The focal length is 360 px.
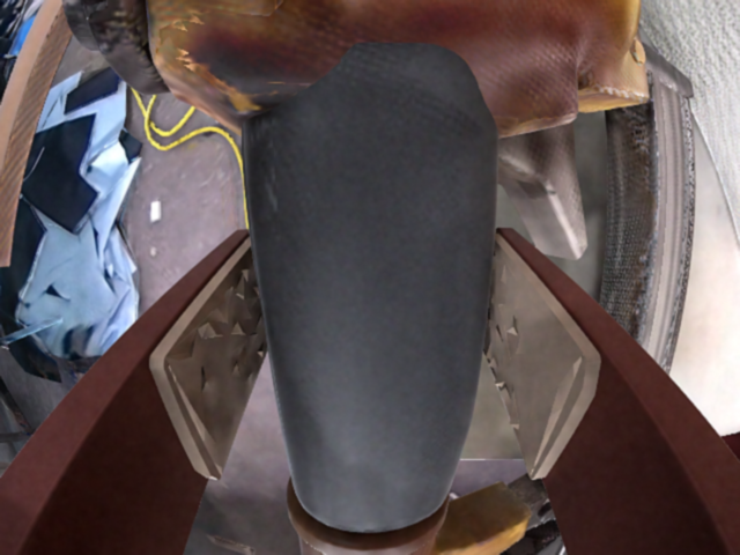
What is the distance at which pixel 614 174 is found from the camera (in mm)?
90

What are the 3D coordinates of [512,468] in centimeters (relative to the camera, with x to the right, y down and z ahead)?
(30.5, 40.8, 65.5)

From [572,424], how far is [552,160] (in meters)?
0.051

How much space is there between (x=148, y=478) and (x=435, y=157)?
5.2cm

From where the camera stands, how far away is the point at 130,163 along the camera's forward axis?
2.492 ft

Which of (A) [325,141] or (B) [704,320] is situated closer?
(A) [325,141]

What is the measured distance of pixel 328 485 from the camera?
0.184ft

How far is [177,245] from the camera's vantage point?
76.4 cm

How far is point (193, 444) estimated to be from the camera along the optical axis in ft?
0.121

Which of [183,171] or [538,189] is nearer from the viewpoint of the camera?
[538,189]

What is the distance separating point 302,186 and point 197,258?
0.807 m

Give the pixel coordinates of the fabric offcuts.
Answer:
(93, 302)

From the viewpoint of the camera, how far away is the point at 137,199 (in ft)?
2.567

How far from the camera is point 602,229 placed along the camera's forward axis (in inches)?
4.77

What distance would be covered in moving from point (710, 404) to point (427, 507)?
0.167m

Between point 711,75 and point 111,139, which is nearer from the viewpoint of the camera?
point 711,75

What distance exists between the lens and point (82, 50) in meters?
0.808

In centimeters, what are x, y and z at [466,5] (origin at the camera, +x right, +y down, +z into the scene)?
(1.4, -4.1, 4.2)
